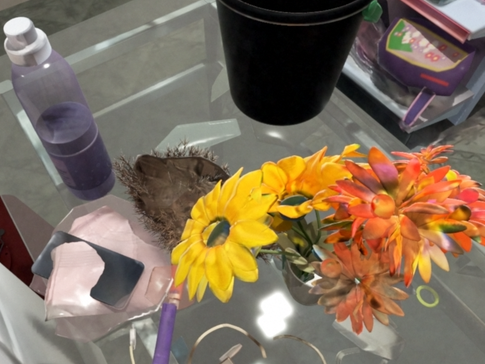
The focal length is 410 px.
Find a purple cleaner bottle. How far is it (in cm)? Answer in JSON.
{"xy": [47, 113], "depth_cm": 48.5}
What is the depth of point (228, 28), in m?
0.578
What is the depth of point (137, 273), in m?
0.551
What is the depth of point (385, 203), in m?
0.283
